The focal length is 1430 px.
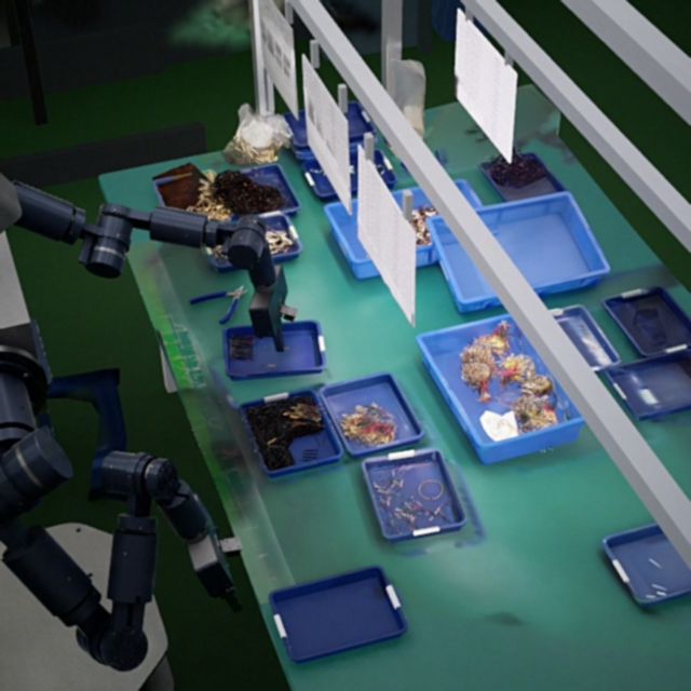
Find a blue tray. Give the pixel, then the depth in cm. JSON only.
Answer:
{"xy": [306, 353], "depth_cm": 313.0}

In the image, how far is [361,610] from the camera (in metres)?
2.574

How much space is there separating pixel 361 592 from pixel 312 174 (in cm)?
139.8

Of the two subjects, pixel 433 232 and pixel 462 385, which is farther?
pixel 433 232

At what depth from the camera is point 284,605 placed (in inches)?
101.83

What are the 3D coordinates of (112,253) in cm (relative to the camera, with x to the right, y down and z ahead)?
(-46.2, -18.3, 285.0)

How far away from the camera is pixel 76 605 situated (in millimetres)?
2244

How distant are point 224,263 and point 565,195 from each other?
32.26 inches

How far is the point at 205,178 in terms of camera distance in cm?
362.4

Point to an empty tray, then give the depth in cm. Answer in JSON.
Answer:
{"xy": [362, 606], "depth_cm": 258.1}

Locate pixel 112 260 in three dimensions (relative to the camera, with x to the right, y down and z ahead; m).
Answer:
(-0.462, -0.168, 2.846)

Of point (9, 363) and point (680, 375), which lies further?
point (680, 375)

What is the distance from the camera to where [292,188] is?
11.782 feet

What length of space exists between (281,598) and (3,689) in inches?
26.42

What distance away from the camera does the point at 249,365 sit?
3.102 m

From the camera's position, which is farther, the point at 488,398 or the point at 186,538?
the point at 488,398

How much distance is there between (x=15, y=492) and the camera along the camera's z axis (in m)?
2.154

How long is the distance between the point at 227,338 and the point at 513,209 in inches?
29.28

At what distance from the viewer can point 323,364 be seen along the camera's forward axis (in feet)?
10.060
